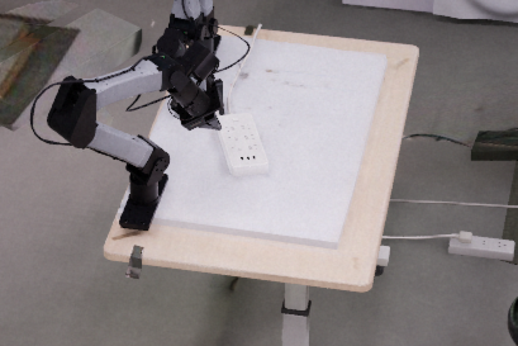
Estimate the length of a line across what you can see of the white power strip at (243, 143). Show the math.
True span ≈ 9.2 cm
Opposite edges: (223, 150), (259, 138)
Span in the image = sqrt((259 - 223)^2 + (150 - 138)^2) = 38 px
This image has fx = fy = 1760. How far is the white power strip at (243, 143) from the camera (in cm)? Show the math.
Distance = focal length * true span / span in the image = 1760 * 9.2 / 38 = 426.1 cm
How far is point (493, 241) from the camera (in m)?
4.900
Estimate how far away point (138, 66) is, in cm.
376.4
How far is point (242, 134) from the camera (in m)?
4.145
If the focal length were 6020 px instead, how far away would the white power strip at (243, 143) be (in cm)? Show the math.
Distance = focal length * true span / span in the image = 6020 * 9.2 / 38 = 1457.5 cm
